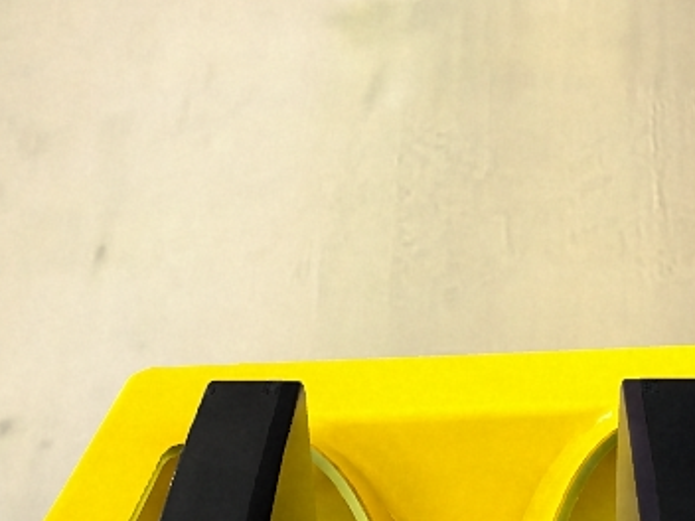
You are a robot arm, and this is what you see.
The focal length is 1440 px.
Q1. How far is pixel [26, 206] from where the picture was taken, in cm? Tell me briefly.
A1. In this image, the depth of pixel [26, 206] is roughly 29.4 cm.

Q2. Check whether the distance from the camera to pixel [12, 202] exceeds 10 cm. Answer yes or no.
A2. Yes

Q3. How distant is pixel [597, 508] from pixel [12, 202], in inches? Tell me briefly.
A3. Taking depth into account, pixel [12, 202] and pixel [597, 508] are 5.9 in apart.

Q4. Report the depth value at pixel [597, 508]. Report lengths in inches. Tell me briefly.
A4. In this image, the depth of pixel [597, 508] is roughly 7.6 in.

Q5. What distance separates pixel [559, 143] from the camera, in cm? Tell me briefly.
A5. Pixel [559, 143] is at a depth of 28.7 cm.

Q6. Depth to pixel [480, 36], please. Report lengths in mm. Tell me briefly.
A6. Along the camera's viewing axis, pixel [480, 36] is 307 mm out.

